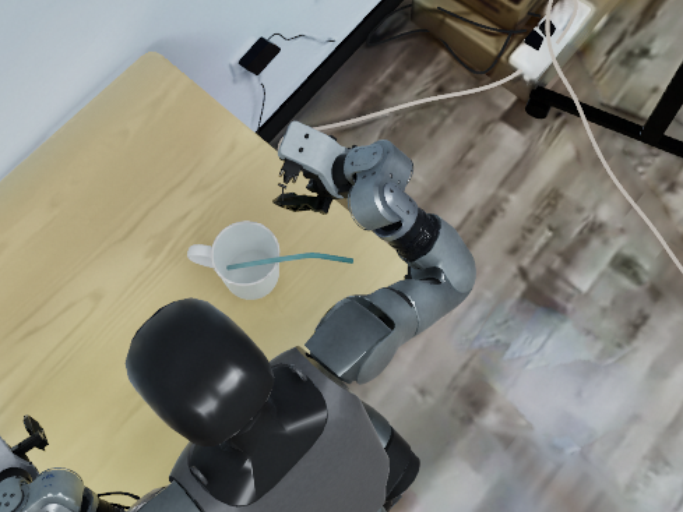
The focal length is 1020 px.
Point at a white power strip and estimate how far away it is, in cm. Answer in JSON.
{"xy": [530, 63], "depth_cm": 230.2}
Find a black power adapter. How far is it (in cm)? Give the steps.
Pixel: (259, 55)
Endpoints: (247, 69), (272, 42)
Size in the image = √((272 - 247)² + (69 - 42)²) = 37 px
Actual size ≈ 7.3 cm
Distance = focal length × actual size / size in the image = 1020 × 7.3 / 37 = 201.2 cm
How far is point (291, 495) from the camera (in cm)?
105.9
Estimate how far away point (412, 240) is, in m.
1.20
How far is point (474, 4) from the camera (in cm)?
237.5
